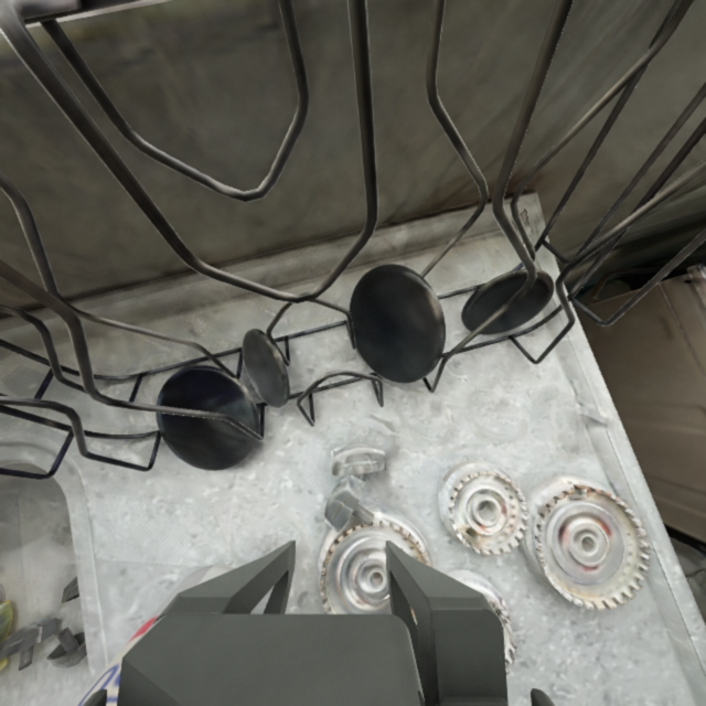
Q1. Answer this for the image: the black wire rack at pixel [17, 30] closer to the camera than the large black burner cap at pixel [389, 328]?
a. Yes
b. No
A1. a

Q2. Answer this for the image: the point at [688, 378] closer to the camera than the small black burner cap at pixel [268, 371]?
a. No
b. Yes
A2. a

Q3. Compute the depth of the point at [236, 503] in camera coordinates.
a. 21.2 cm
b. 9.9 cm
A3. a

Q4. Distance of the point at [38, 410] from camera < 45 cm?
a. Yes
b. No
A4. a

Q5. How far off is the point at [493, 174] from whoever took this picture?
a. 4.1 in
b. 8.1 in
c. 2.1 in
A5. b

